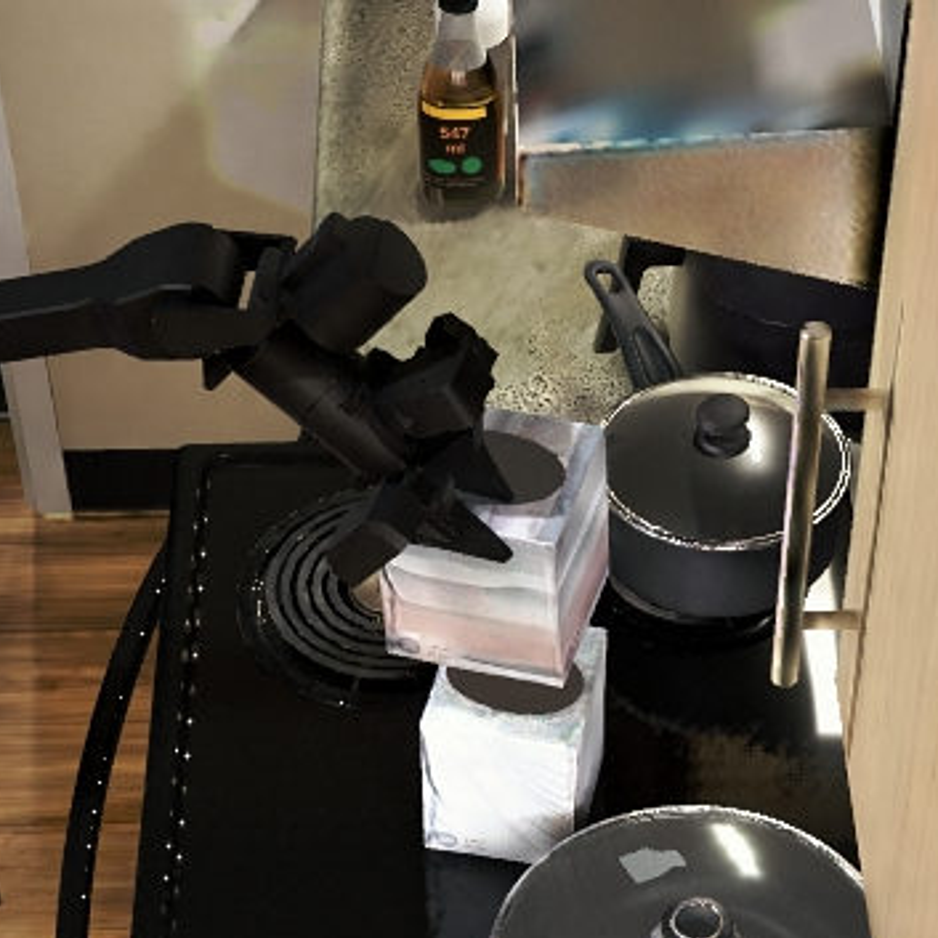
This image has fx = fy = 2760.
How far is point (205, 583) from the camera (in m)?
2.101
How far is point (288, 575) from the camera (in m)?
2.090
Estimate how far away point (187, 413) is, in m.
3.351
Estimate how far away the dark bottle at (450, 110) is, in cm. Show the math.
True span ~ 7.5 cm
Endpoints: (417, 110), (502, 110)
Span in the image = 502 - 417 = 85 px
Distance = focal length * true span / span in the image = 2760 * 7.5 / 85 = 243.5 cm
